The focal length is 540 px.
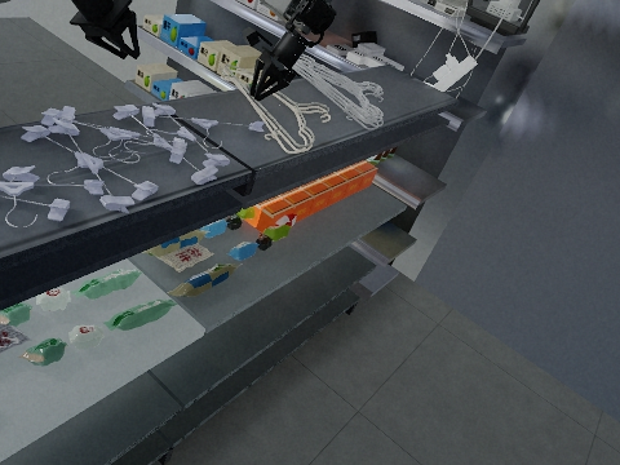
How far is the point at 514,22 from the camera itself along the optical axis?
2.03 metres

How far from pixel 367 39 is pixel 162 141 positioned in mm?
1637

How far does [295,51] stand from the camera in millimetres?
1147

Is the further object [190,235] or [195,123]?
[190,235]

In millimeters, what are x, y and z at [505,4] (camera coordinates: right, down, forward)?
(709, -831, 2010)

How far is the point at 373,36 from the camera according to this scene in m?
2.46

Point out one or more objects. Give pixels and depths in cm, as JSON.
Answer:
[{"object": "green pack", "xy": [124, 322], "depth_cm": 121.6}, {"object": "carton", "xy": [173, 25], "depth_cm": 283.0}]

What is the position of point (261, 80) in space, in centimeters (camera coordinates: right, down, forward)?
(-10.6, -32.8, 115.7)

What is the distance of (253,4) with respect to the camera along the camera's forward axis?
98.62 inches

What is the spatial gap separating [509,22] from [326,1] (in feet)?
3.65

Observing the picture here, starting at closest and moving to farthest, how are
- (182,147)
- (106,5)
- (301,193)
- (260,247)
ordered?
(106,5), (182,147), (260,247), (301,193)

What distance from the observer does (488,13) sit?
6.622 ft

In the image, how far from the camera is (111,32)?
0.87 metres

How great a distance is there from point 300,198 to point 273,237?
0.784 ft

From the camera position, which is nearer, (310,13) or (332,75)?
(310,13)

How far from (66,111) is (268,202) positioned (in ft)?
2.75

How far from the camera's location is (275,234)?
65.58 inches

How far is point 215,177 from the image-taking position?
3.330 feet
